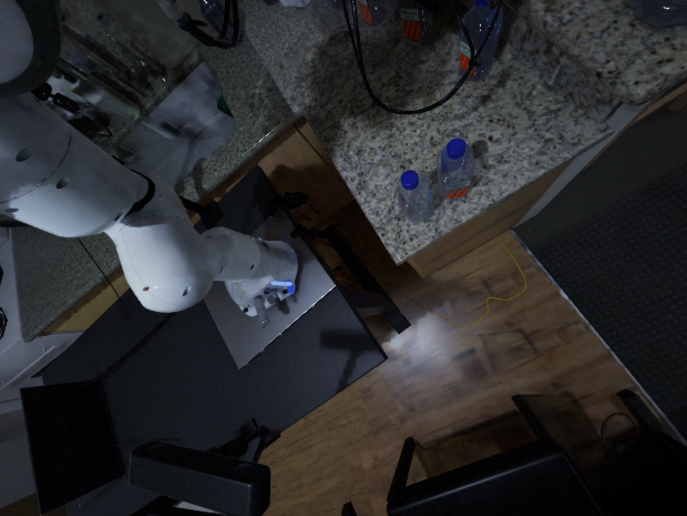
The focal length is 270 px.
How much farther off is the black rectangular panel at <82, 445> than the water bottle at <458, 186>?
265 mm
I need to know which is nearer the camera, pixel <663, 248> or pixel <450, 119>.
pixel <450, 119>
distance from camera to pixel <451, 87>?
663 mm
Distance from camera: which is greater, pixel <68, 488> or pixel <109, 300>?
pixel <109, 300>
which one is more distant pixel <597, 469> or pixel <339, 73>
pixel <597, 469>
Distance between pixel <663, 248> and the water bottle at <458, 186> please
1229 mm
